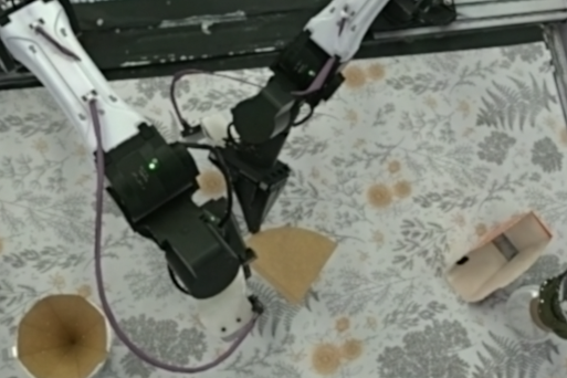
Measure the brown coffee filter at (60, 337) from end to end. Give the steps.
True size ≈ 10.4 cm
Edge pixels: (30, 308), (94, 370)
Apparent size = √((94 − 30)² + (370 − 308)²) = 89 px
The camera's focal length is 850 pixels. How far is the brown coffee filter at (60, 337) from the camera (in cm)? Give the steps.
Depth = focal length × true size / apparent size = 850 × 10.4 / 89 = 99.3 cm
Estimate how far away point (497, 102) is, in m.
1.439
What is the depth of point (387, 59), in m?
1.417
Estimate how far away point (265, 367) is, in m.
1.239
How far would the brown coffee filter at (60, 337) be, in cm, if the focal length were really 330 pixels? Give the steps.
Depth = focal length × true size / apparent size = 330 × 10.4 / 89 = 38.6 cm
